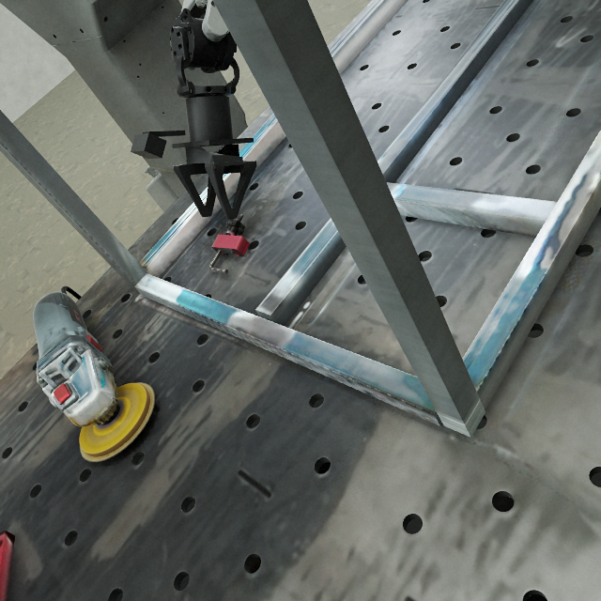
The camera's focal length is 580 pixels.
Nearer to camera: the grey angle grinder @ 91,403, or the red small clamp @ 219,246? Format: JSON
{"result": "grey angle grinder"}
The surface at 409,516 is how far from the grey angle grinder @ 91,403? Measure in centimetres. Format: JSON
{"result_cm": 35.1}
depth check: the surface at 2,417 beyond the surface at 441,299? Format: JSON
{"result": true}
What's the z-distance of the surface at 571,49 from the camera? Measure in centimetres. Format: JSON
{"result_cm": 76.0}
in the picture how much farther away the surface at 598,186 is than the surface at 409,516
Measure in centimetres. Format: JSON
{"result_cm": 9.0}
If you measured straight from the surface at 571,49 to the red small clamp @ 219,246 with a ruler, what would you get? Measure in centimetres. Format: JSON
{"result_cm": 53.2}
